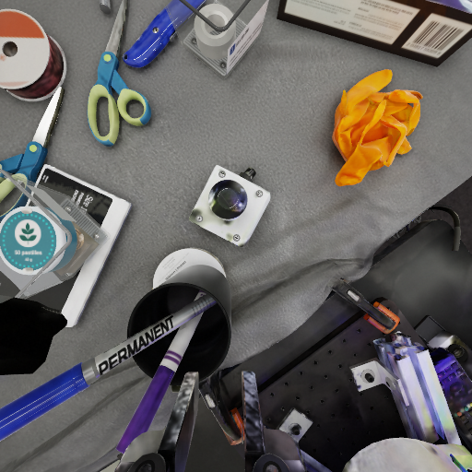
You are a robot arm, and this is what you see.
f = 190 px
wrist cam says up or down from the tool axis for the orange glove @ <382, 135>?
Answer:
up
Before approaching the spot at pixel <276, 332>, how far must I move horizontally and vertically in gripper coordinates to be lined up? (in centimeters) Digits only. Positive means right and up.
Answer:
(6.4, -5.0)
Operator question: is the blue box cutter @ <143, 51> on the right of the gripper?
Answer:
No.
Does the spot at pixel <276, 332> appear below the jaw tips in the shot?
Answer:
No.
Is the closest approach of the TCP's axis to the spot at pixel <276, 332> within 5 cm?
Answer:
No.
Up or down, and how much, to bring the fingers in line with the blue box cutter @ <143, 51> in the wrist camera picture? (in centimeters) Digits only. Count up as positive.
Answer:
33.3
